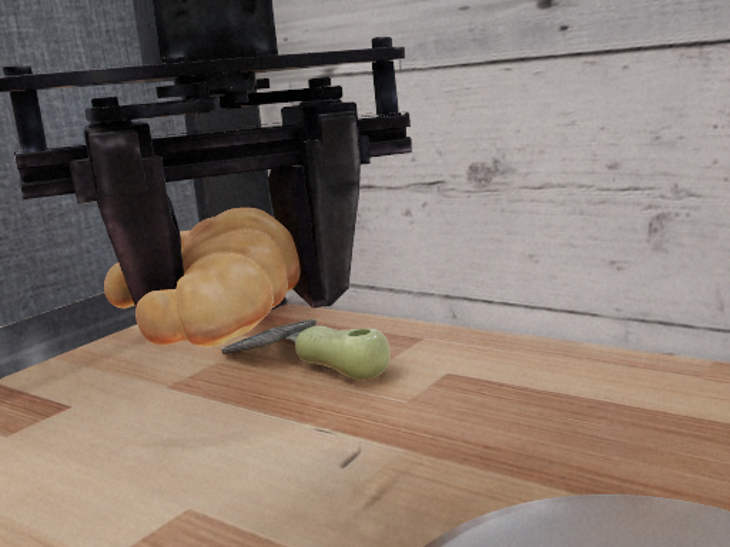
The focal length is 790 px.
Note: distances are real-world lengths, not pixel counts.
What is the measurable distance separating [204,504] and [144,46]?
133 millimetres

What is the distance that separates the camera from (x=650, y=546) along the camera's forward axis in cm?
13.9

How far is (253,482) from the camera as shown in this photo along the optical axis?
0.248m

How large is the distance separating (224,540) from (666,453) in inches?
5.19

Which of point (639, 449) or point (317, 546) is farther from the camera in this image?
point (639, 449)

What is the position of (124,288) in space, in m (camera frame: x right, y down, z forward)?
(-0.065, 0.004, 0.215)

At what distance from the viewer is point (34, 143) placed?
7.26 inches

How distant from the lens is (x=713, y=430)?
248 millimetres

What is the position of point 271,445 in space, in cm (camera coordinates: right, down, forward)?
(-3.2, 5.9, 27.1)

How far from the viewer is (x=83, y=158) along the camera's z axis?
0.614 ft

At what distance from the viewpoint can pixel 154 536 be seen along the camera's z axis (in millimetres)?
225

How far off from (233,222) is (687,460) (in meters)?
0.148

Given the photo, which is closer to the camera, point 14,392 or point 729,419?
point 729,419

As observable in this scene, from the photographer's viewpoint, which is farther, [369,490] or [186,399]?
[186,399]

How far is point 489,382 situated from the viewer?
0.989 ft

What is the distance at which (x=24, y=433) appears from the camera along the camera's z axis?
0.303 m

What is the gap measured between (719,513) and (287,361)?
0.734 ft

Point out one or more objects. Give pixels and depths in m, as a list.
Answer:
- croissant (247, 261): 0.187 m
